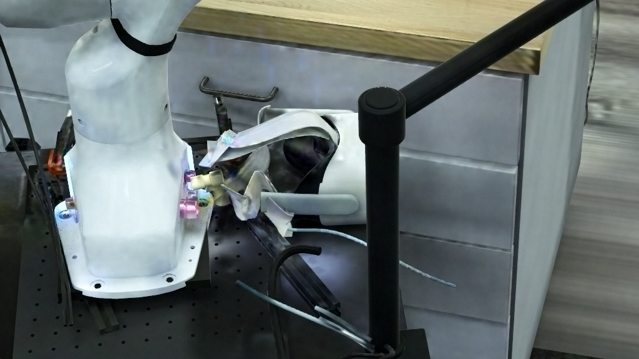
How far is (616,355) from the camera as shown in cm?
262.6

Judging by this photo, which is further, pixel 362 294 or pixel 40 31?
pixel 40 31

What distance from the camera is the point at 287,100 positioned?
203.1cm

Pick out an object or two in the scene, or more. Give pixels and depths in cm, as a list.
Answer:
- headset (322, 130): 175.7 cm
- drawer (467, 187): 201.8 cm

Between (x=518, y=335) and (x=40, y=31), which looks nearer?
(x=40, y=31)

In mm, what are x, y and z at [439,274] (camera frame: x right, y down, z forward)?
(173, 137, 2132)

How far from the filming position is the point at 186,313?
5.446 ft

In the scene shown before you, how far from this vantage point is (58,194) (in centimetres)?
180.8

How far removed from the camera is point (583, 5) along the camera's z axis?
5.139ft

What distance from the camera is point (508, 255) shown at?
6.792ft

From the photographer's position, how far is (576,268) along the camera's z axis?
2.812 meters

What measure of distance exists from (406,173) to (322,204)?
335mm

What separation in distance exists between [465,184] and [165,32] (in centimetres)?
60.3

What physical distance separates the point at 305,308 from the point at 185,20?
1.667 ft

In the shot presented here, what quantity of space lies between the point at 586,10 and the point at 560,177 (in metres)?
0.295

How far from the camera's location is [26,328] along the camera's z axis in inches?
65.05

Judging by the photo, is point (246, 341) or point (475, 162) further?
point (475, 162)

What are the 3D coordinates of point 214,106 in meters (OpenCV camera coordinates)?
(-0.135, -0.095, 1.908)
